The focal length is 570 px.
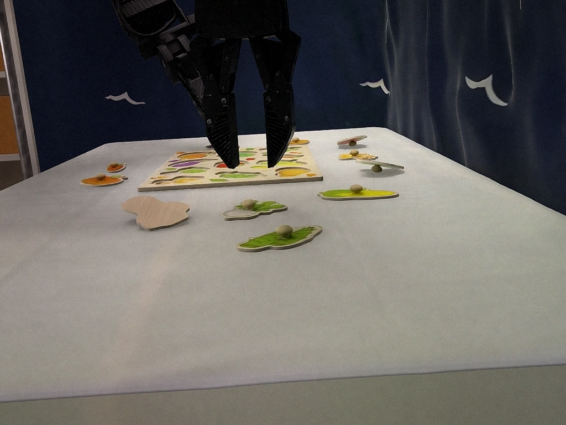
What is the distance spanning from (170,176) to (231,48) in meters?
0.263

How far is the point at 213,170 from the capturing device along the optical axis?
75.9 cm

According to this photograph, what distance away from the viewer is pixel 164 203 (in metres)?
0.542

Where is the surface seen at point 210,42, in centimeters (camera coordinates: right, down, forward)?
(-6.7, -15.7, 52.5)

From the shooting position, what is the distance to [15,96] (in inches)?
48.86

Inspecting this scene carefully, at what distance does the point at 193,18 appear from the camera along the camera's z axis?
1013 mm

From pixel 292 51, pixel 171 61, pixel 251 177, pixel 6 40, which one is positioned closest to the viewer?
pixel 292 51

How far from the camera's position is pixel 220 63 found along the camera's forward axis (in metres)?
0.528

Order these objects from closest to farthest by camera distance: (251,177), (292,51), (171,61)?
(292,51) → (251,177) → (171,61)

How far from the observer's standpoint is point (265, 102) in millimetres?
520

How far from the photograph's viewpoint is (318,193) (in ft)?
1.966

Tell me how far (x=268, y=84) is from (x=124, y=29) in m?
0.714

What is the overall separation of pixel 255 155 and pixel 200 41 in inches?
14.04

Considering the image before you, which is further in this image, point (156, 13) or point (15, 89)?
point (15, 89)

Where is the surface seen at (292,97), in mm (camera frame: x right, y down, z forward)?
(9, -108, 532)

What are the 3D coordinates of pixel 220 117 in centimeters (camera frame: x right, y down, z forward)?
(-5.8, -8.9, 53.4)

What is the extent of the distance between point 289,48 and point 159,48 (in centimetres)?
52.7

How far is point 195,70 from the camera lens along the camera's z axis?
95.6 cm

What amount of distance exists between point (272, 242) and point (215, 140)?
0.146m

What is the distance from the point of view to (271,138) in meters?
0.528

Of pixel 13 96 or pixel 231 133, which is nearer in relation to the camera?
pixel 231 133

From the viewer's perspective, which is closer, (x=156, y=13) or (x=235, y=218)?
(x=235, y=218)

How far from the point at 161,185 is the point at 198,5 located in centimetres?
24.7
